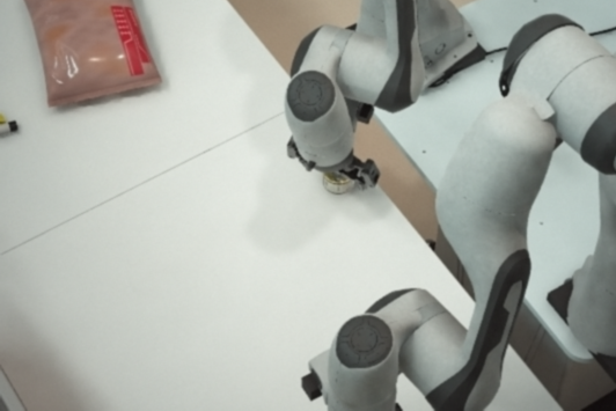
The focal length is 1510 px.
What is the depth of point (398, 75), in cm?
212.4
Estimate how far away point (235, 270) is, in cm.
232.4
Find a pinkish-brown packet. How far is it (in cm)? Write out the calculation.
Location: (104, 27)
Edge pixels: (39, 49), (141, 23)
Span in pixels = sqrt((141 - 39)**2 + (49 - 23)**2) = 105 px
True span ~ 17.3 cm
Distance = focal length * true span / span in pixels = 1510 * 17.3 / 105 = 248.8 cm
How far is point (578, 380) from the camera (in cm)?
273.4
